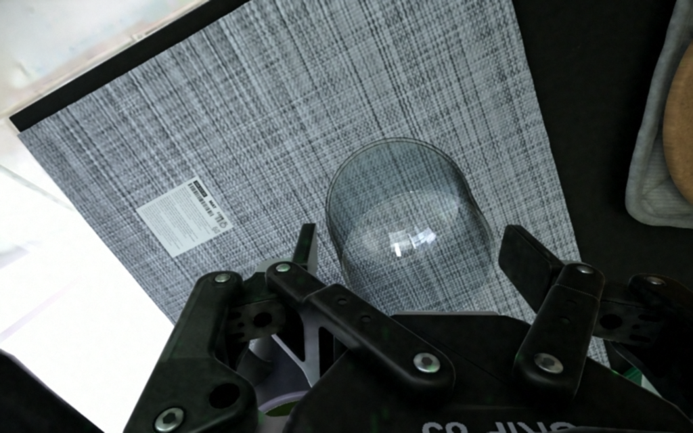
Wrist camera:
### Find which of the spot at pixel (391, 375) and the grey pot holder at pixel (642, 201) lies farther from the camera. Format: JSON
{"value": "grey pot holder at pixel (642, 201)"}

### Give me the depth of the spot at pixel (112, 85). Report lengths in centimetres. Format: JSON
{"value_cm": 22.7}

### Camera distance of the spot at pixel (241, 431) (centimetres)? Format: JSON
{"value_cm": 6.7}

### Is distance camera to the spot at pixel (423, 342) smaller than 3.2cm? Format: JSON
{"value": false}

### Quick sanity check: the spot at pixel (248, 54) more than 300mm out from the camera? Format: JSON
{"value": false}

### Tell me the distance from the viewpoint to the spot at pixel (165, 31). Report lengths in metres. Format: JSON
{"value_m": 0.218}

